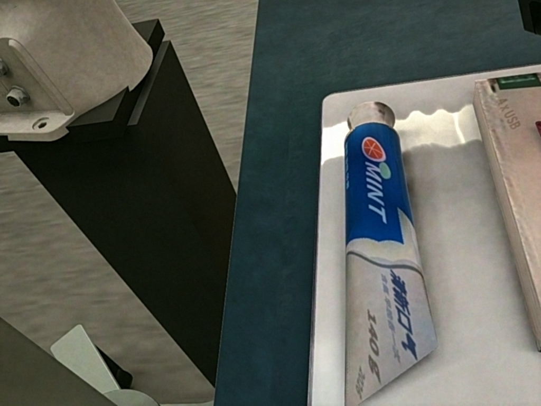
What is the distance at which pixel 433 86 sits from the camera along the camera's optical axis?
371 millimetres

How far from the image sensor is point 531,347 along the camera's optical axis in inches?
9.14

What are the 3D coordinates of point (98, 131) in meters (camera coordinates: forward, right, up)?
(0.435, -0.152, 0.063)

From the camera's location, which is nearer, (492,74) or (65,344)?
(492,74)

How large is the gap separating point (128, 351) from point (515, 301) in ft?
3.39

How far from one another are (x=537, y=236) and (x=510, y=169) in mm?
47

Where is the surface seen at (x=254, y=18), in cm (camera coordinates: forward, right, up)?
(202.5, -6.6, 75.9)

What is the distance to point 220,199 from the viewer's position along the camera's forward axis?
2.125ft

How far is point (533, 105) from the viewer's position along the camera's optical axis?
303 mm

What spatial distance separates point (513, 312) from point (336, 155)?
0.15 metres

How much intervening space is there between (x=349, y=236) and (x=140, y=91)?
11.58 inches

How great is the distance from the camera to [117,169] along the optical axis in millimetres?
494

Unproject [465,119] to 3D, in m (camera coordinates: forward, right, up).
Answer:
(0.340, 0.135, 0.058)

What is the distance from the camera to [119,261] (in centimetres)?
62.6

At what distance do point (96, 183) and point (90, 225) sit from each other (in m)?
0.08

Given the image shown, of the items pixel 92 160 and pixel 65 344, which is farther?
pixel 65 344

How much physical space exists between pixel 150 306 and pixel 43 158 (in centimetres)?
29.8

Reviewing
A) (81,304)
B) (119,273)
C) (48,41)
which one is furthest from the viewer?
(81,304)

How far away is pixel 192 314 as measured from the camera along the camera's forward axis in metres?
0.72

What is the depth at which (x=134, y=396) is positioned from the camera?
66.3 centimetres

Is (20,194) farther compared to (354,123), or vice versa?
(20,194)

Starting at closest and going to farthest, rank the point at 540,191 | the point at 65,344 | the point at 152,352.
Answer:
the point at 540,191, the point at 65,344, the point at 152,352

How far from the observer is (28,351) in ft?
1.48
